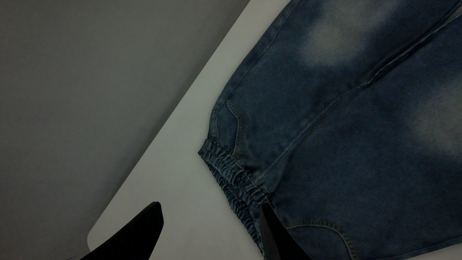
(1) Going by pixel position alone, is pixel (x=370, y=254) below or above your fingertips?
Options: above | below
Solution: below
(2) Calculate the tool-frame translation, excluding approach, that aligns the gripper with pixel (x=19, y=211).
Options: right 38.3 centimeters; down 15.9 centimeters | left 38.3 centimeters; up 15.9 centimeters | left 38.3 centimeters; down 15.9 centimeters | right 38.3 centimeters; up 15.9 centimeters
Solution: left 38.3 centimeters; down 15.9 centimeters
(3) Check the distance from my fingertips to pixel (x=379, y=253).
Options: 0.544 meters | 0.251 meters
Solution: 0.251 meters
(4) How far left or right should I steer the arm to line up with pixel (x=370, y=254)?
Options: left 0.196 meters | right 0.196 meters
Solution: right 0.196 meters
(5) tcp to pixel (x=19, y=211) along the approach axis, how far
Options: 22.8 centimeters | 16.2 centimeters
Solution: 16.2 centimeters
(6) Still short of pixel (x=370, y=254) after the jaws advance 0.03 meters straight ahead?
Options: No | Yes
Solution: Yes
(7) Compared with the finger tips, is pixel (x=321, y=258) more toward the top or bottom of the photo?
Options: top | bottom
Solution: bottom
